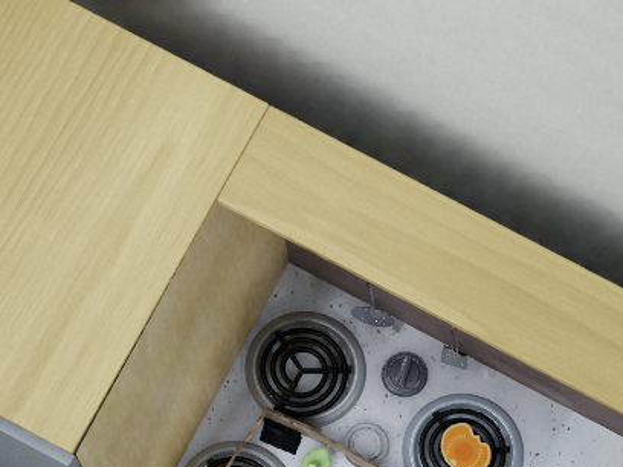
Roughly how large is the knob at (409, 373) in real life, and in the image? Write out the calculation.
Physical size ≈ 5.2 cm
Edges: (381, 373), (427, 373)
Size in the image = 427 - 381 = 46 px
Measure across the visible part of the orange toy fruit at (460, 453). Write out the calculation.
Physical size ≈ 4.7 cm
Edges: (449, 465), (479, 435)
Size in the image = sqrt((479 - 449)^2 + (465 - 435)^2) = 42 px
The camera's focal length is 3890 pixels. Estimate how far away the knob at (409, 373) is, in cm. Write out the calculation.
Depth = focal length * physical size / size in the image = 3890 * 5.2 / 46 = 439.7 cm
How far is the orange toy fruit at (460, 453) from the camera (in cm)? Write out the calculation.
Depth = focal length * physical size / size in the image = 3890 * 4.7 / 42 = 435.3 cm
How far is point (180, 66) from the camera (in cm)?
387.1
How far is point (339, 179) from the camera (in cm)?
384.9
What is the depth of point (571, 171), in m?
3.849
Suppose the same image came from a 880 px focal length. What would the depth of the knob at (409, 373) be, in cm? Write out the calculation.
Depth = focal length * physical size / size in the image = 880 * 5.2 / 46 = 99.5 cm
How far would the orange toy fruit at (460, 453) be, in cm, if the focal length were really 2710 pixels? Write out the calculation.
Depth = focal length * physical size / size in the image = 2710 * 4.7 / 42 = 303.3 cm
